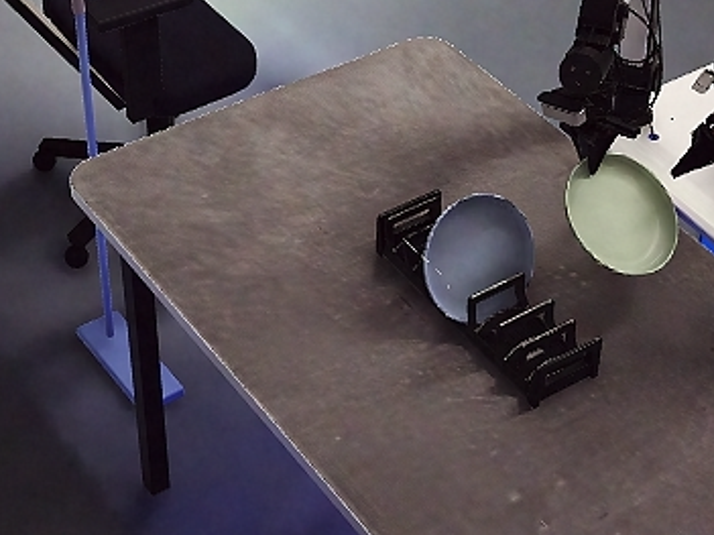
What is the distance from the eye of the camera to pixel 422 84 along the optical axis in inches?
112.71

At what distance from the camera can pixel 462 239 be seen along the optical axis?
2.395 metres

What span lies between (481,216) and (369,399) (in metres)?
0.329

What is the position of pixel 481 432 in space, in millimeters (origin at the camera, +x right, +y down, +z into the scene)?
(174, 230, 2262)

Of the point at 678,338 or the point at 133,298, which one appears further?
the point at 133,298

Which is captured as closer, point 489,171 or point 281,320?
point 281,320

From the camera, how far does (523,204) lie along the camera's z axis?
2628 mm

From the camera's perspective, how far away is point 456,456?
2228 millimetres

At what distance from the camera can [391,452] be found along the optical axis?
7.316 feet

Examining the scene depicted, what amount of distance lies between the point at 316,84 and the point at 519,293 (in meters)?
0.653

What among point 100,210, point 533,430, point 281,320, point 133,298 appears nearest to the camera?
point 533,430

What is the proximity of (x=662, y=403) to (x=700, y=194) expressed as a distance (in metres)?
0.484

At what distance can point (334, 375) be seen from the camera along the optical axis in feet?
7.662

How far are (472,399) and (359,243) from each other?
0.369 metres

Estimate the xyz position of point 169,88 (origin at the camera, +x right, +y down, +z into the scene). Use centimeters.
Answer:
(-38.0, -36.4, 329.2)

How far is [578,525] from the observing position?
2144 mm

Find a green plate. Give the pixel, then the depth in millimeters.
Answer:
(617,212), 2406 millimeters

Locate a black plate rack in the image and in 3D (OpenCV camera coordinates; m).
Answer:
(533, 375), at (0.247, 0.151, 2.259)

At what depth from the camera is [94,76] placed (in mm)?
3174
